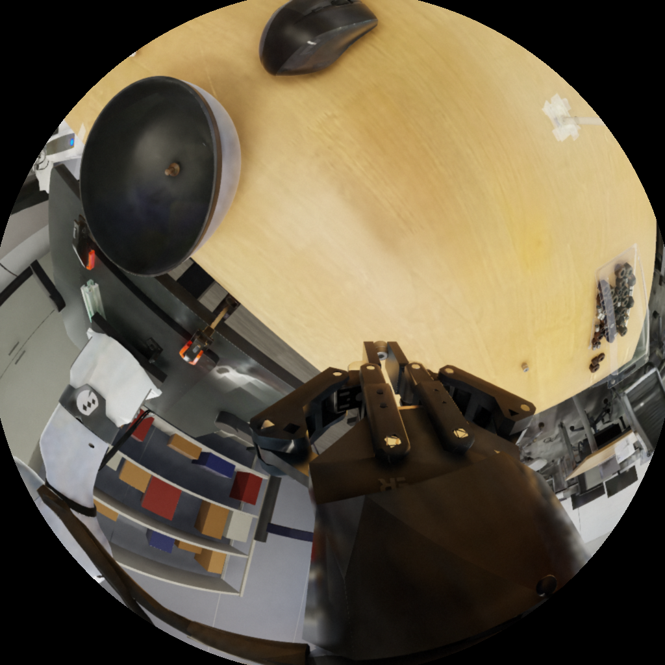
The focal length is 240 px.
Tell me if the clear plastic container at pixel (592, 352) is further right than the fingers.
Yep.

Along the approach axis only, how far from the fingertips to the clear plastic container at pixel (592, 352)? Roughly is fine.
About 6 cm.

